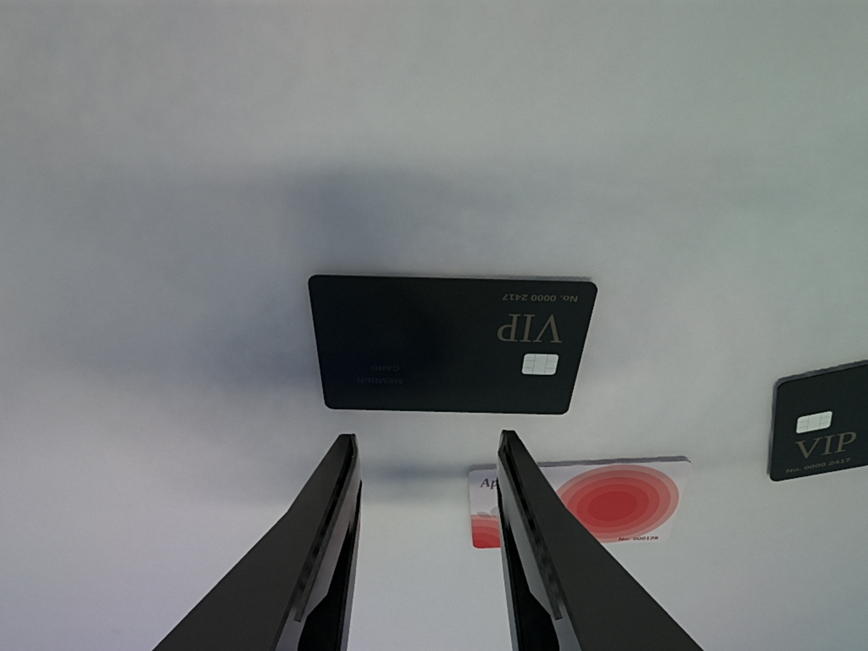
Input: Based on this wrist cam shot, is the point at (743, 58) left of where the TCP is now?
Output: no
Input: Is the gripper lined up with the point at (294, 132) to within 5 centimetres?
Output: no
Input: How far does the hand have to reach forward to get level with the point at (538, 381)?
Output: 3.7 centimetres
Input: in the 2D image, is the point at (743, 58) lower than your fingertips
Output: no
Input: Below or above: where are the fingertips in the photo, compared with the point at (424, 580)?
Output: above
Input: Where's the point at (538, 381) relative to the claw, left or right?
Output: right
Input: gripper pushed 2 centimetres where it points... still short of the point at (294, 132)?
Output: yes
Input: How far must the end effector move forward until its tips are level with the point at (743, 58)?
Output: 4.1 centimetres
